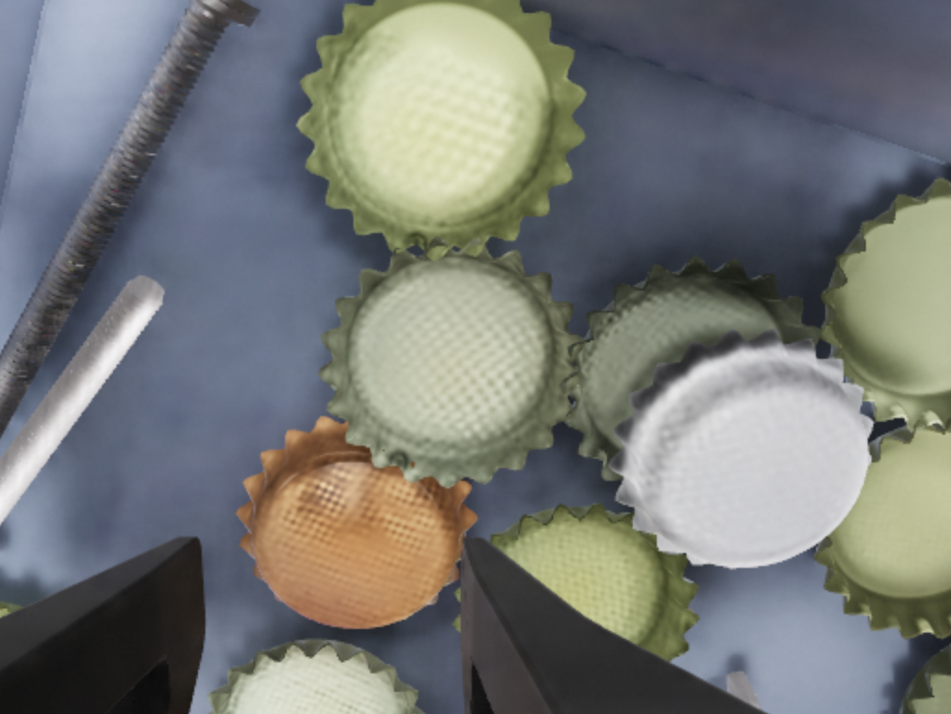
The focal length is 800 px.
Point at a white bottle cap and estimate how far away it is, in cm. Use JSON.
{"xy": [750, 480], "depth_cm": 9.2}
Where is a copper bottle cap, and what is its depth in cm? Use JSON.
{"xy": [317, 548], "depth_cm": 10.2}
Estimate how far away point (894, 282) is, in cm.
9.9
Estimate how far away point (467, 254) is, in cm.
9.6
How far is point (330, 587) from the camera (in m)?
0.104
